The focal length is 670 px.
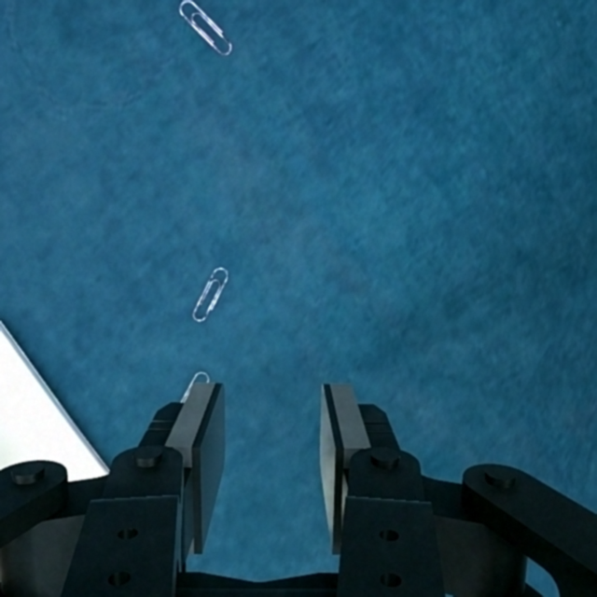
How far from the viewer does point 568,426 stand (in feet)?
1.098

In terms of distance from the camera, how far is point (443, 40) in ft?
0.964

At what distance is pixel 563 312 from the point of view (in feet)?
1.054

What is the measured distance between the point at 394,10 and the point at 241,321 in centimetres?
15.5

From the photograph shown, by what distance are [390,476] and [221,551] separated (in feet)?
0.872

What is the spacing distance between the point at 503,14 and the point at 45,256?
0.233 meters

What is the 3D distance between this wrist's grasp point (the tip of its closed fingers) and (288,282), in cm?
16.8

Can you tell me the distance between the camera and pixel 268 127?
302 millimetres

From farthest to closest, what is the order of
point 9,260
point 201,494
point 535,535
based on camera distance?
1. point 9,260
2. point 201,494
3. point 535,535

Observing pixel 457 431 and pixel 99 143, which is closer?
pixel 99 143

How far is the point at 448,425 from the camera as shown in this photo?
334 mm

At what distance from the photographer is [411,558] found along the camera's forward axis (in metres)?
0.081

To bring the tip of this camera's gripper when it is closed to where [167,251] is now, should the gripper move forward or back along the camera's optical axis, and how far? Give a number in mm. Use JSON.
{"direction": "forward", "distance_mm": 160}

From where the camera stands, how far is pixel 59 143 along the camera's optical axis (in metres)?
0.303

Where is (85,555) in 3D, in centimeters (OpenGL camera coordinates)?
(-2.6, -3.1, -8.1)

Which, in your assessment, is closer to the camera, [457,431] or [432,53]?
[432,53]

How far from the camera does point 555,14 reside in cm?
29.1

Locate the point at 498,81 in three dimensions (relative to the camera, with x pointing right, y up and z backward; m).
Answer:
(0.089, 0.096, -0.298)

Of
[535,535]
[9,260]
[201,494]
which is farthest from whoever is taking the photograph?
[9,260]

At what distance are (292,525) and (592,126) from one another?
241 millimetres

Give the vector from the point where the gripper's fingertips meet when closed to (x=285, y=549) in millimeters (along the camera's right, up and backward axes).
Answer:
(0, -100, -195)

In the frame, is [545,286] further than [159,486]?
Yes

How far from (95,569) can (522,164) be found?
27.6 centimetres

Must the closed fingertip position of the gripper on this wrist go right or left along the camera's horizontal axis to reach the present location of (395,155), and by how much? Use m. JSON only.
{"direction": "right", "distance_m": 0.050}

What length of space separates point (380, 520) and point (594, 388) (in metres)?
0.277

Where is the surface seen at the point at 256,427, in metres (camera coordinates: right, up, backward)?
(-0.021, -0.064, -0.335)

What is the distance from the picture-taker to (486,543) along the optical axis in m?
0.107
